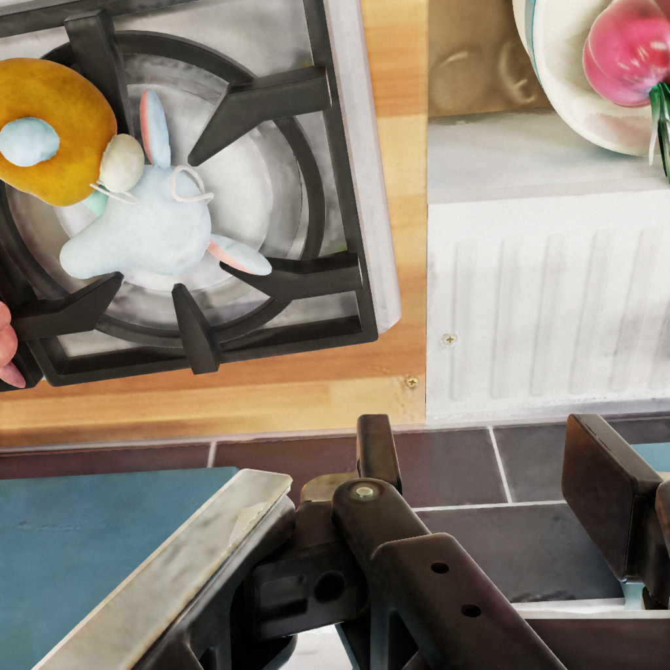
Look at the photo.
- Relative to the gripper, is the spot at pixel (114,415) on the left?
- Yes.
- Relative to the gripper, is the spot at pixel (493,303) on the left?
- No.
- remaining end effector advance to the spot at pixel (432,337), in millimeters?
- 139 millimeters.
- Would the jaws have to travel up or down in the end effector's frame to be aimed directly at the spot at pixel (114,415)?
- Down.
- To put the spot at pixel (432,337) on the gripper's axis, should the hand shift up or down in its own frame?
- Down.
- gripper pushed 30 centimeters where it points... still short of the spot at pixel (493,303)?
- No.
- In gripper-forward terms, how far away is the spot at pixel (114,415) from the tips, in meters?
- 0.155 meters.
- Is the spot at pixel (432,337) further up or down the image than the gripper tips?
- Up.
